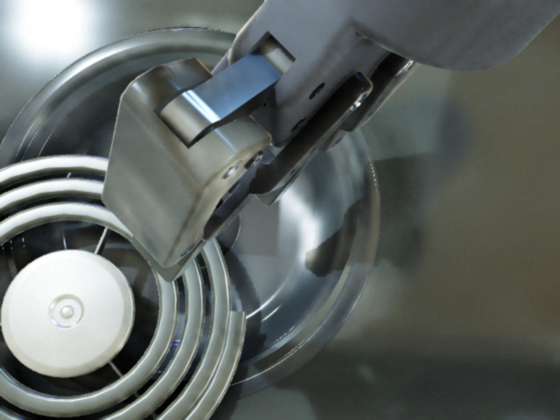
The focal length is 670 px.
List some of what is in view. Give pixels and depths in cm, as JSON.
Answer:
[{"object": "burner", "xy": [63, 323], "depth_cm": 29.2}]

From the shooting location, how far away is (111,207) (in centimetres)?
18.0

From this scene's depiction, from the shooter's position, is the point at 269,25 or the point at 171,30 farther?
the point at 171,30

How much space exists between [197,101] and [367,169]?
6.97 inches

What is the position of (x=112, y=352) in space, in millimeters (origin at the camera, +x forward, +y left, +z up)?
(290, 73, -62)

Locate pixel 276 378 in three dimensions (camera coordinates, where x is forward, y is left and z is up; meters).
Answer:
(0.296, 0.001, -0.075)

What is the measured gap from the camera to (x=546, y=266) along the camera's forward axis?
0.301 meters

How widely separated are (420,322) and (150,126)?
0.196m

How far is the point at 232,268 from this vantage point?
1.091 ft

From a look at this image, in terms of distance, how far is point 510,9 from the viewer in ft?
0.434

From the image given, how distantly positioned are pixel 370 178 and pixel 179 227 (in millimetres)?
165

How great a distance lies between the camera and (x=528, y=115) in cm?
31.1

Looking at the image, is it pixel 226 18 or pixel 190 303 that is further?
pixel 226 18

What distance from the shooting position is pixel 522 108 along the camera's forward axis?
1.022ft

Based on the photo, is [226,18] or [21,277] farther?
[226,18]

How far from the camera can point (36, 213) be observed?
30.0 cm

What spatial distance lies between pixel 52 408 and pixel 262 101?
0.190 m

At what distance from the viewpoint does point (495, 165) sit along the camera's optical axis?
0.308 m
